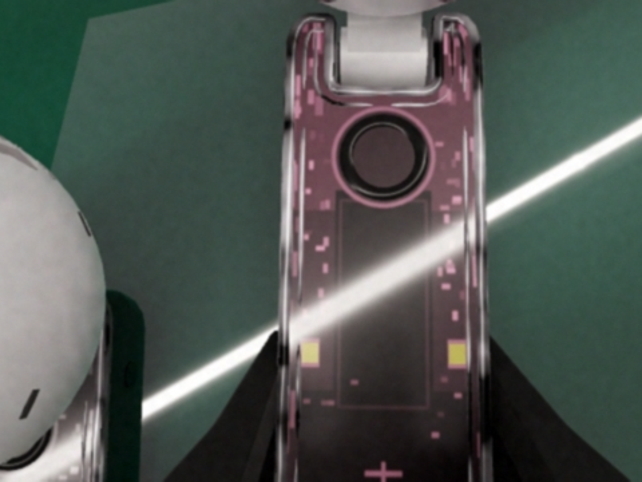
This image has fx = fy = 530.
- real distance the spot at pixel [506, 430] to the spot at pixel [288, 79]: 7.9cm
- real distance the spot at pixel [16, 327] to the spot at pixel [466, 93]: 8.8cm
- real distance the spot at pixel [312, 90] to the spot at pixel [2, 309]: 6.7cm
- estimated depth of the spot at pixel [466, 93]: 10.6cm
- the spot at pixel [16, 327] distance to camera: 7.5cm
